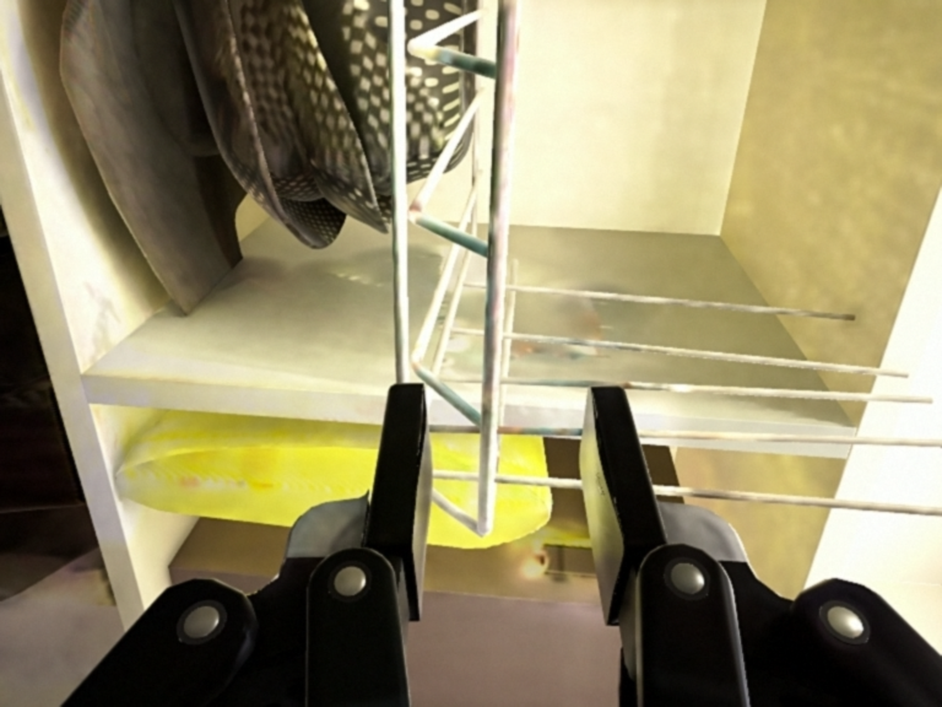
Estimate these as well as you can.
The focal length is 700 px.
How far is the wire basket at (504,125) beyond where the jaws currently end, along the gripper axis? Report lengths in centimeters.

approximately 5.3 cm

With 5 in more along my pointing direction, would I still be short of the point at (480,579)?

yep

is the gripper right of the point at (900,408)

nope

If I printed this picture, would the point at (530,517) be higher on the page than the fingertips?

nope

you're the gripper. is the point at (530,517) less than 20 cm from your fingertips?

nope

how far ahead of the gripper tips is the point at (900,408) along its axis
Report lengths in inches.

approximately 6.0 in

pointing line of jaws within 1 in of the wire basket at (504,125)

nope

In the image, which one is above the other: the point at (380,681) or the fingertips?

the fingertips

